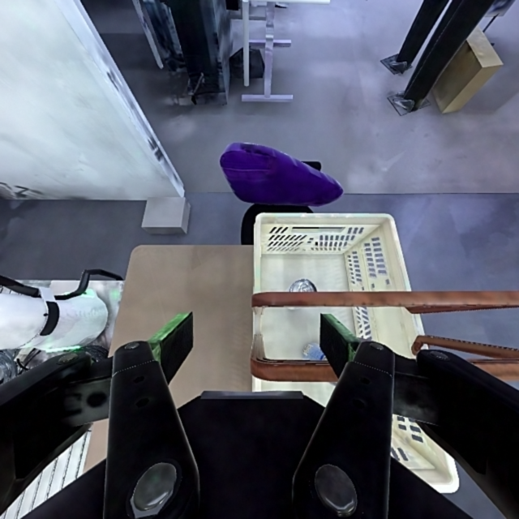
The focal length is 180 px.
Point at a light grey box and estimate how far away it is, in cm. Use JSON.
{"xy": [157, 209], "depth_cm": 142.7}
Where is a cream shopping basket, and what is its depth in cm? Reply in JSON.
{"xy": [279, 354], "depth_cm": 43.3}
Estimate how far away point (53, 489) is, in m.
0.455
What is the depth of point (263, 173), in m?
0.782
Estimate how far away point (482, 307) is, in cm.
19.1
